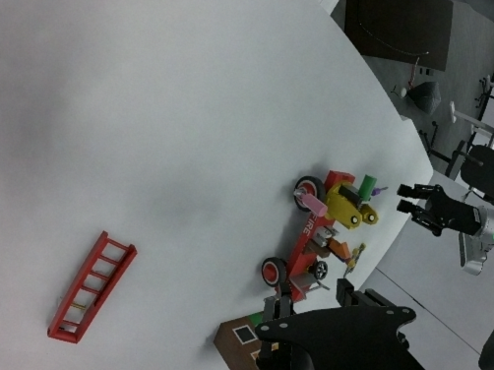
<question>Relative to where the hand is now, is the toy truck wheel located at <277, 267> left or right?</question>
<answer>left</answer>
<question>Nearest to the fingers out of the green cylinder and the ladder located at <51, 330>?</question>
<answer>the green cylinder</answer>
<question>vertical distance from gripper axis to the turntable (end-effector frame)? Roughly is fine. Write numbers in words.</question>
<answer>up by six centimetres</answer>
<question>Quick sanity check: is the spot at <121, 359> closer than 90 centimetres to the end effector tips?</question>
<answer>yes</answer>
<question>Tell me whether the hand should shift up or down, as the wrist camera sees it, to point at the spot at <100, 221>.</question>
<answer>up</answer>
